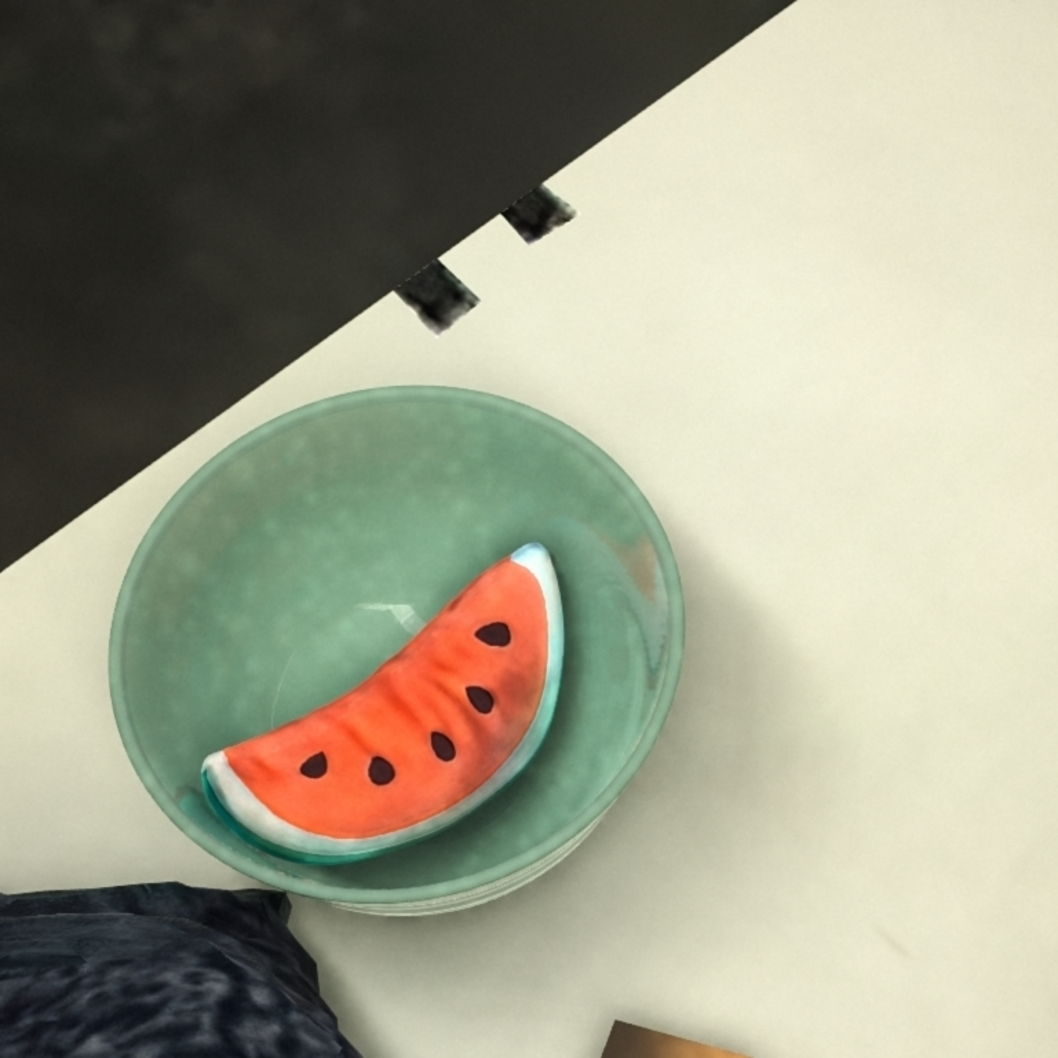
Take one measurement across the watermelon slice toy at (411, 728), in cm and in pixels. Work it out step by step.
Physical size ~ 5.1 cm
Edges: (374, 672), (469, 814)
Apparent size = sqrt((469 - 374)**2 + (814 - 672)**2) = 171 px
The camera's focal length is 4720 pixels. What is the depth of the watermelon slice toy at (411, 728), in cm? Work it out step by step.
Distance = focal length * physical size / apparent size = 4720 * 5.1 / 171 = 140.8 cm
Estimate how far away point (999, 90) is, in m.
1.535
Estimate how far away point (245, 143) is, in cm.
247.9
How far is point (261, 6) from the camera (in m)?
2.521
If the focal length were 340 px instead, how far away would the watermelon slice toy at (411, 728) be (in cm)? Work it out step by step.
Distance = focal length * physical size / apparent size = 340 * 5.1 / 171 = 10.1 cm
